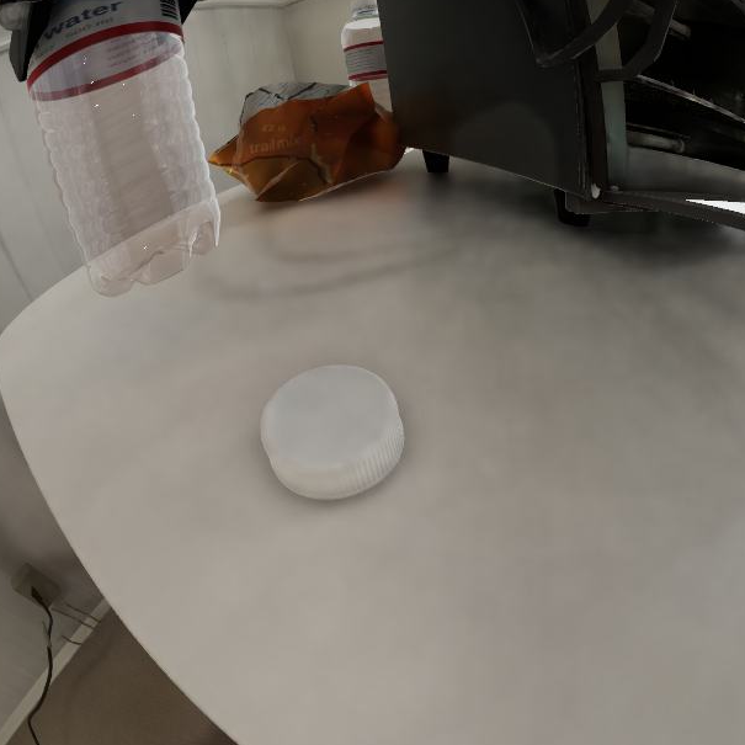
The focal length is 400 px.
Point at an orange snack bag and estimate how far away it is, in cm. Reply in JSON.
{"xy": [320, 131], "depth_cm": 23.5}
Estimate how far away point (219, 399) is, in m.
0.10
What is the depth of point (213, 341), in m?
0.12
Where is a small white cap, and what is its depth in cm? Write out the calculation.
Position in the image: (342, 418)
Edge pixels: (267, 454), (397, 410)
Size in pixels = sqrt((397 - 267)**2 + (454 - 410)**2) = 137 px
Actual size ~ 2.6 cm
Depth = focal length * actual size / size in pixels = 400 * 2.6 / 137 = 7.6 cm
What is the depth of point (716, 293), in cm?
11.6
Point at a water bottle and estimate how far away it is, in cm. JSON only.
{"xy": [152, 155], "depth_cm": 9.9}
